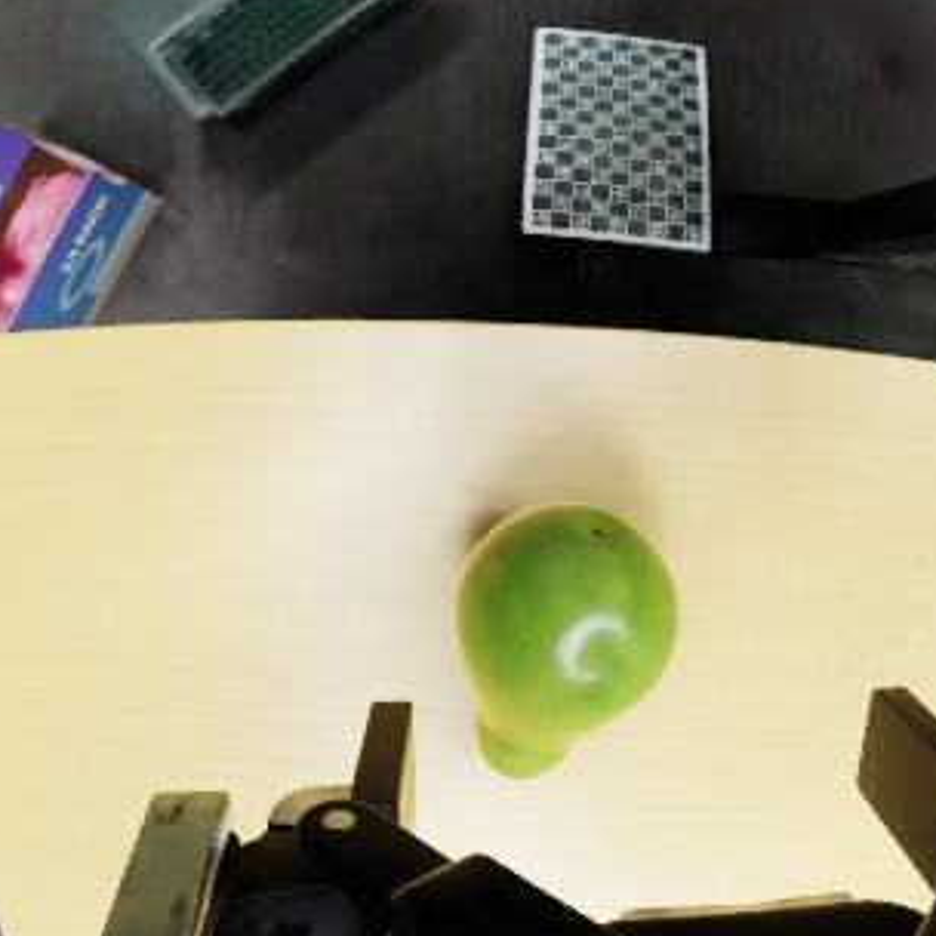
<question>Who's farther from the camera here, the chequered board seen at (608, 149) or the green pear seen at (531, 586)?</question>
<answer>chequered board</answer>
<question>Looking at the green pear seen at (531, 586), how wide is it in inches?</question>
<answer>2.5</answer>
